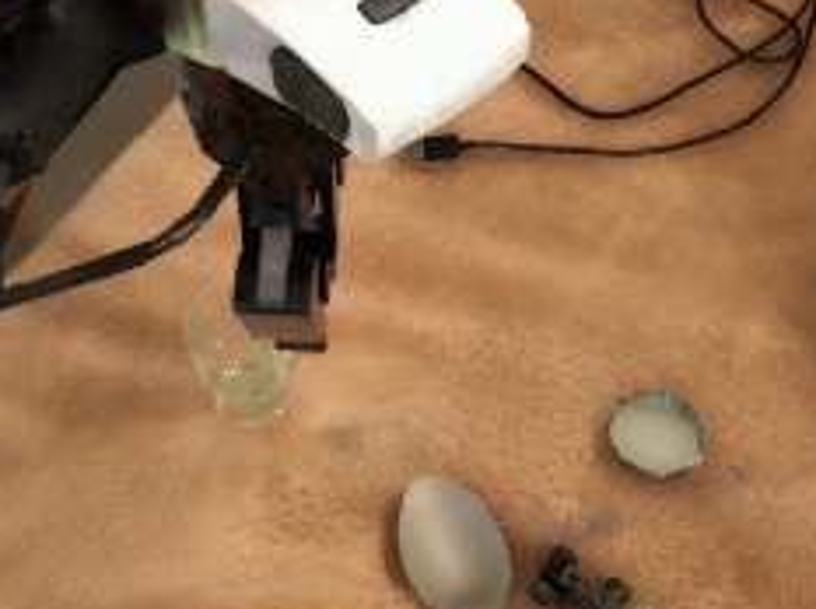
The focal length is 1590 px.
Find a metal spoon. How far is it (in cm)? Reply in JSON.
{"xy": [457, 523], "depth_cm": 67.3}
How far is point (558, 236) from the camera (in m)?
0.776
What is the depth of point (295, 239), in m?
0.573
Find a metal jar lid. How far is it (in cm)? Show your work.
Location: (646, 418)
Opposite edges: (606, 435), (706, 435)
Size in pixels = 706 − 606 = 100 px
Physical size ≈ 4.4 cm
Distance = focal length × physical size ÷ size in pixels = 1590 × 4.4 ÷ 100 = 70.0 cm
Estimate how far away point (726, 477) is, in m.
0.694
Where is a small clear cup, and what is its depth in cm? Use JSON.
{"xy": [257, 393], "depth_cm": 67.7}
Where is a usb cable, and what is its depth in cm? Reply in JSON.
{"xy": [446, 148], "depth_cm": 80.1}
